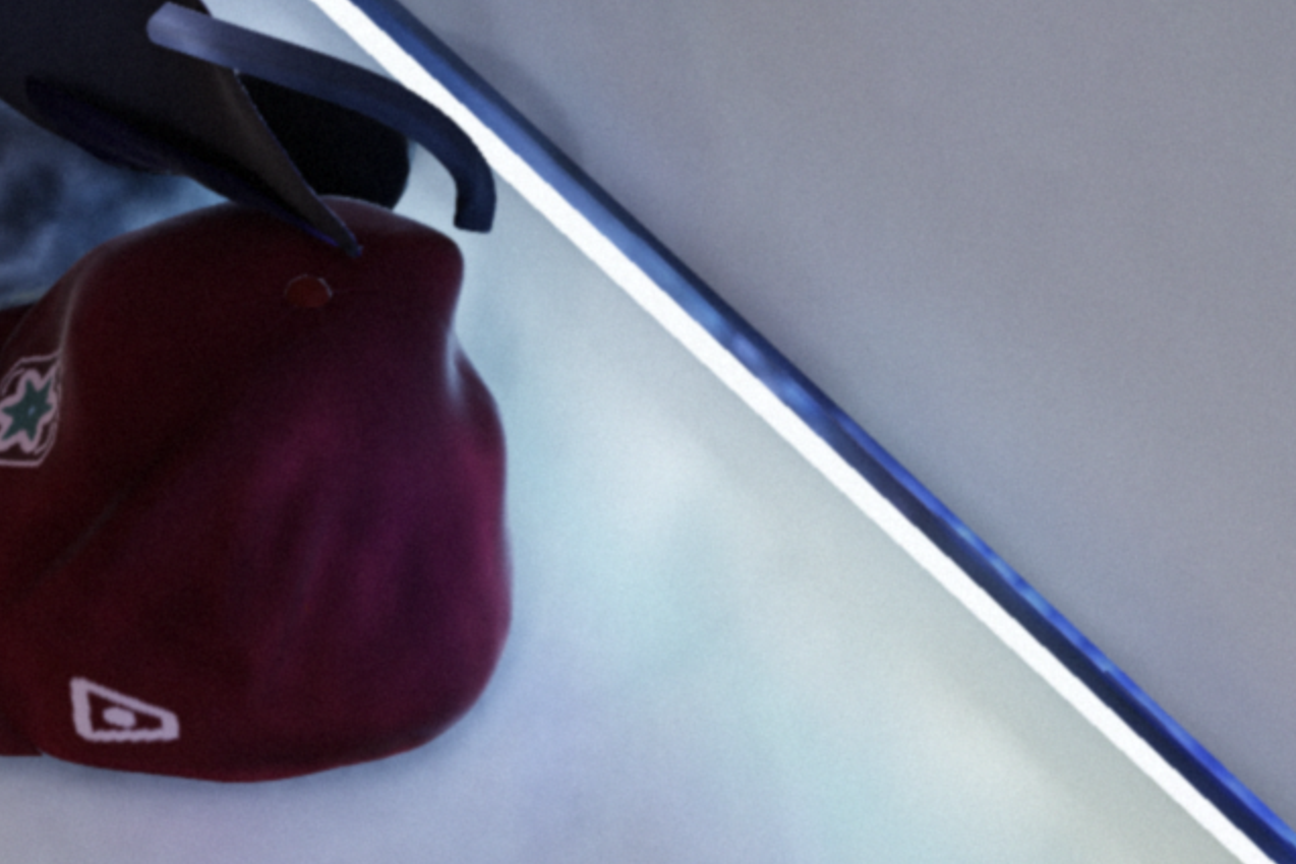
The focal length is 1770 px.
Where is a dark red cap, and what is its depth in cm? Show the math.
Location: (127, 588)
Endpoints: (78, 260), (111, 770)
Span in pixels = √((111 - 78)² + (770 - 260)²) = 511 px
Actual span ≈ 16.7 cm
Depth = focal length × actual span / span in pixels = 1770 × 16.7 / 511 = 57.8 cm
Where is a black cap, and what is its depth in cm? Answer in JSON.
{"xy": [151, 94], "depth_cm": 60.2}
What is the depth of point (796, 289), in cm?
61.9
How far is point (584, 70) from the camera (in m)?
0.64
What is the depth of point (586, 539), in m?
0.65
